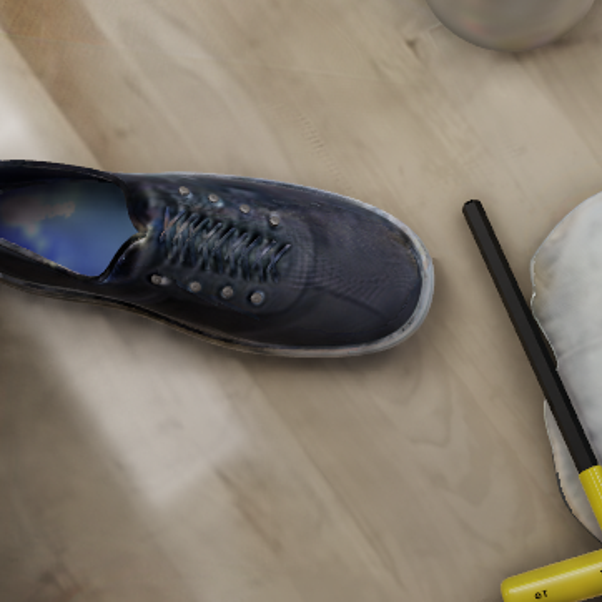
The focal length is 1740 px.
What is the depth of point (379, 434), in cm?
87.8
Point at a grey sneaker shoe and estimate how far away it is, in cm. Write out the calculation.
Location: (75, 220)
Edges: (202, 340), (223, 174)
Span in pixels = sqrt((223 - 202)^2 + (340 - 174)^2) = 167 px
True span: about 8.4 cm
Depth = focal length * true span / span in pixels = 1740 * 8.4 / 167 = 87.5 cm
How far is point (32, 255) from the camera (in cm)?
82.8
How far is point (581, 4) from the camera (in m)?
0.91
